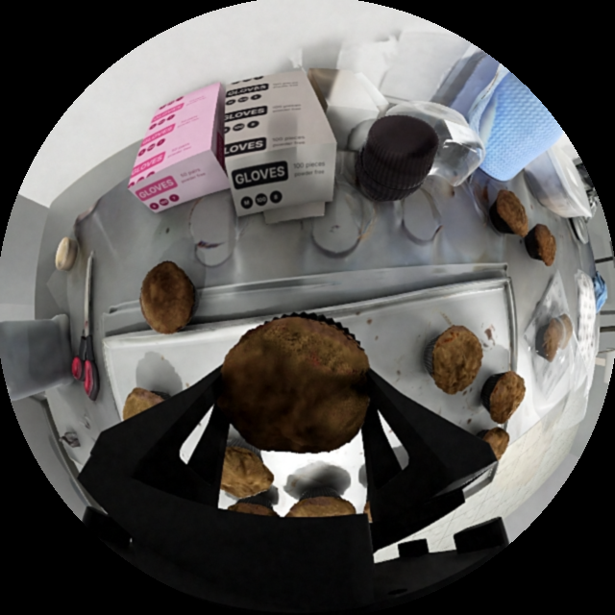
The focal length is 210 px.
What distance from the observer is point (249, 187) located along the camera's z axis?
0.199 metres

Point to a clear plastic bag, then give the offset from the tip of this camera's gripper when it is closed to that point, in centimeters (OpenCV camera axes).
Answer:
(546,332), offset (41.2, 1.0, 9.1)

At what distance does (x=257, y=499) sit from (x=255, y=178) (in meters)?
0.392

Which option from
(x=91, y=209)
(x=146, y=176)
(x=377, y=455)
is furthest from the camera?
(x=91, y=209)

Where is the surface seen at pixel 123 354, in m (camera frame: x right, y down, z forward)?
(-0.251, 0.063, 0.212)

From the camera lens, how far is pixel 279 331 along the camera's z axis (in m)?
0.086

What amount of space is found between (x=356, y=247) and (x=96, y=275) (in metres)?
0.387

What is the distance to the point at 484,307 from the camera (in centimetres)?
23.0

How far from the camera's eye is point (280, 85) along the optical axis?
170 mm

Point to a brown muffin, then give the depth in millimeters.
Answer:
(311, 360), 82 millimeters

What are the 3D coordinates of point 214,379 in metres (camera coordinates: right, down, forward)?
(-0.038, 0.029, 0.079)

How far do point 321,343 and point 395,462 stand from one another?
0.067 meters

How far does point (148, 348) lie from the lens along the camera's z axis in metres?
0.214

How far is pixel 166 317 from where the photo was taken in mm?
169

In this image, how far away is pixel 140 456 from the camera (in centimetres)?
3.1

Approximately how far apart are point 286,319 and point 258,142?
0.191 m

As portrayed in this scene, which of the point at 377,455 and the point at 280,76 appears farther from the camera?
the point at 280,76

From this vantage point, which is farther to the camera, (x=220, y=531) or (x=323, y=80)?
(x=323, y=80)

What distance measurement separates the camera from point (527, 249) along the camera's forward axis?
240 millimetres
